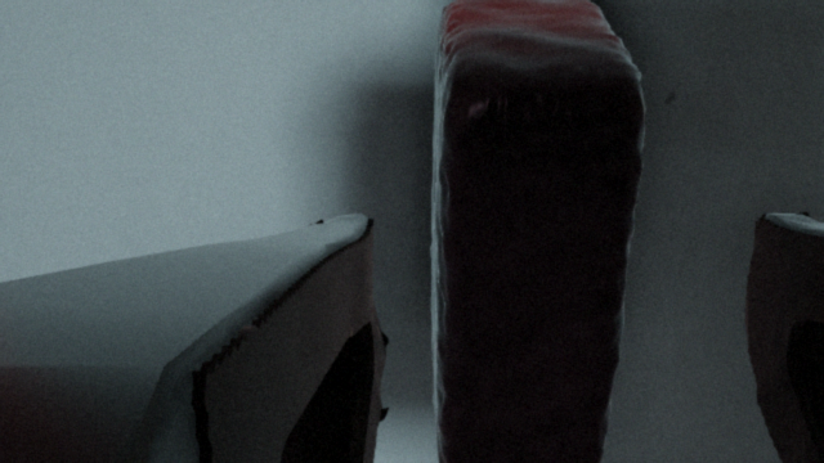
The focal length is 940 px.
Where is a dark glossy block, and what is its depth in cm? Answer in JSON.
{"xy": [504, 143], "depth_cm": 10.8}
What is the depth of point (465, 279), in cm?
11.8
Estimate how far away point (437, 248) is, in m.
0.121
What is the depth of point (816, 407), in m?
0.087
